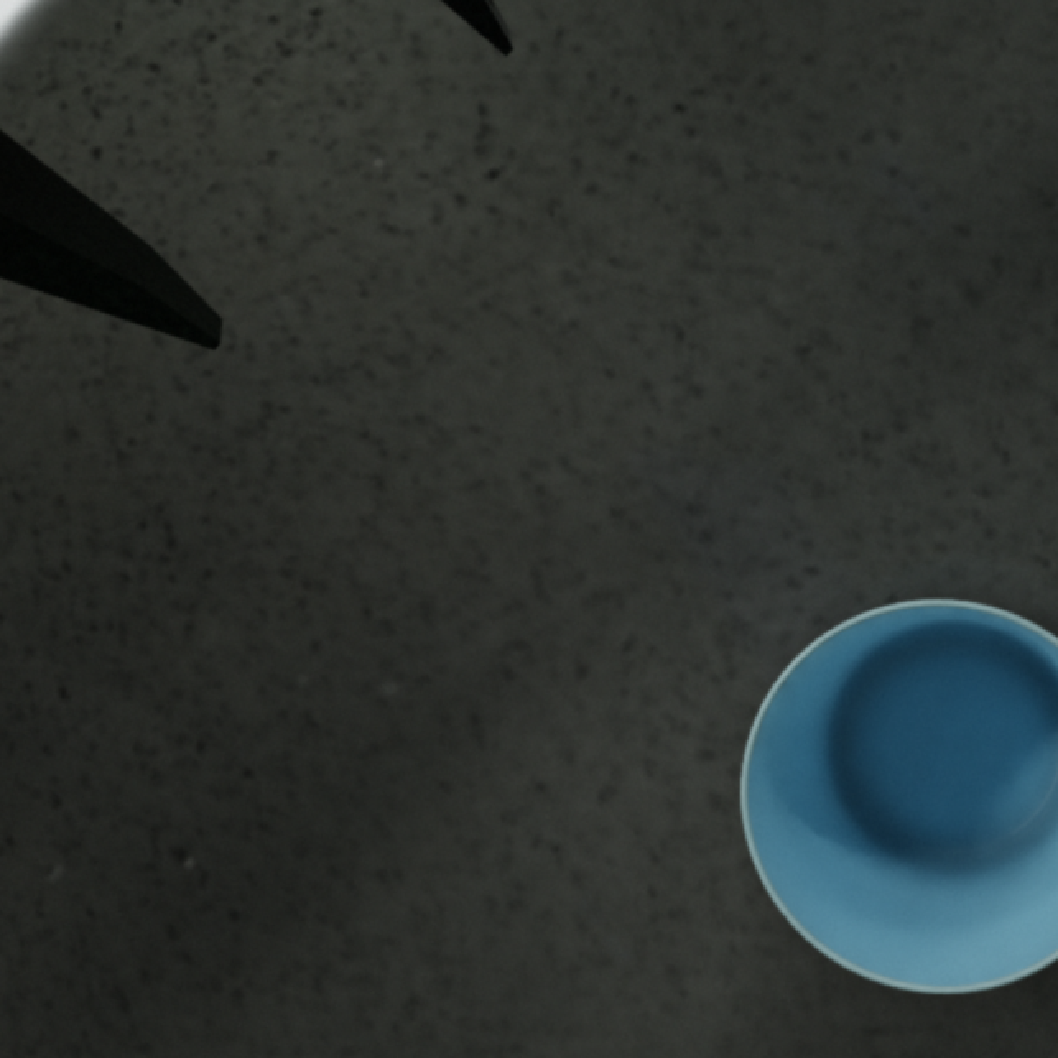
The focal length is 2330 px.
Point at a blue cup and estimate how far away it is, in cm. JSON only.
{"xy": [899, 802], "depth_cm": 54.4}
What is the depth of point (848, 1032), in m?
0.554
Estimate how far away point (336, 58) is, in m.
0.564
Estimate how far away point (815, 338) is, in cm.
54.6
